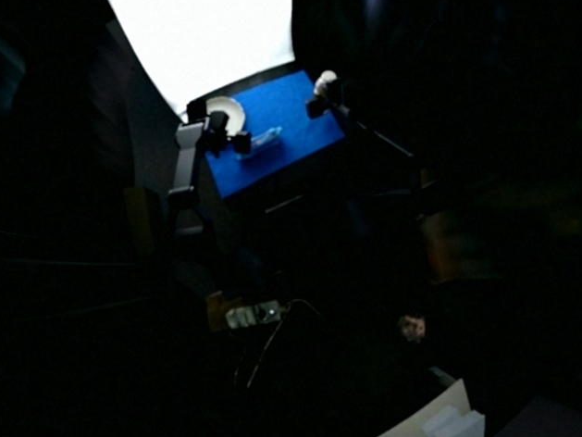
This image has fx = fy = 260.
> How much larger is the depth of the blue packet @ (270,140) than that of the surface at (444,178)?
Options: 126 centimeters | 18 centimeters | 66 centimeters | 35 centimeters
35 centimeters
> depth of the surface at (246,85)
Options: 94 centimeters | 180 centimeters
94 centimeters
> Say which is more distant from the camera: the surface at (310,113) or the surface at (343,206).
Options: the surface at (310,113) | the surface at (343,206)
the surface at (343,206)
> Judging from the image, how far is the blue packet @ (270,140) from the surface at (208,242)?
Options: 128 centimeters | 49 centimeters | 79 centimeters | 206 centimeters
49 centimeters
> Does the surface at (208,242) appear deeper in the image than the surface at (334,106)?
Options: No | Yes
No
> What depth does the camera see the surface at (251,81) at?
Options: 205 centimeters | 94 centimeters
94 centimeters
> Taking depth into account, what's the distance between the surface at (343,206) and the surface at (310,113)?
Options: 24 centimeters | 35 centimeters | 17 centimeters
35 centimeters
